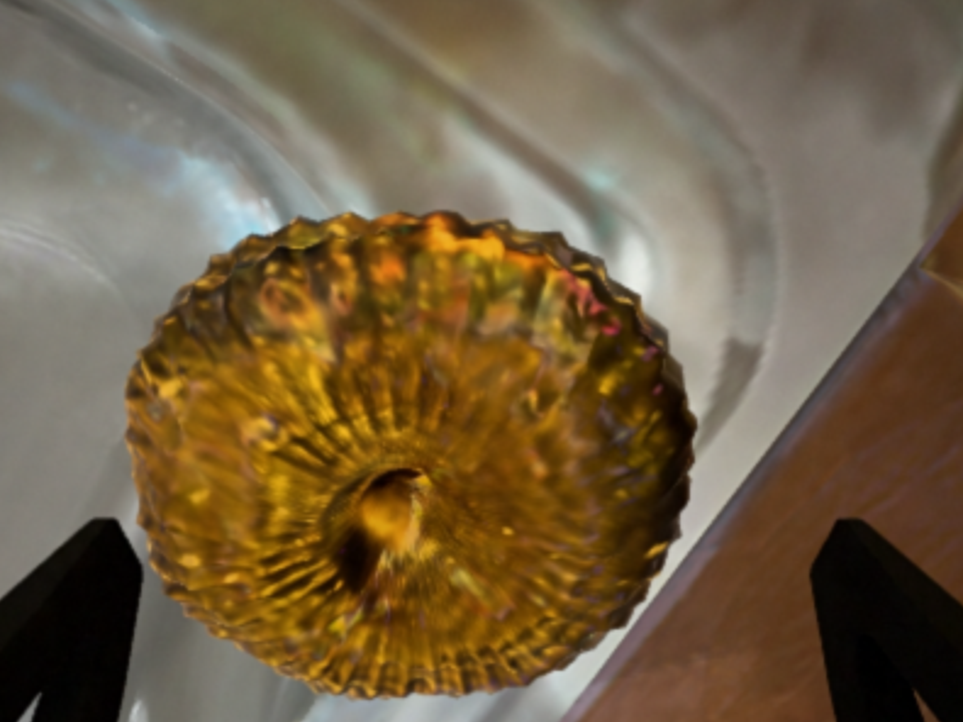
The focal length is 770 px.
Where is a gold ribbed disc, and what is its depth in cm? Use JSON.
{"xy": [525, 464], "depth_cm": 10.7}
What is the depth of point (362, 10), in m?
0.115
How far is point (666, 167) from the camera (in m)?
0.133
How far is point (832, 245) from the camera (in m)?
0.142
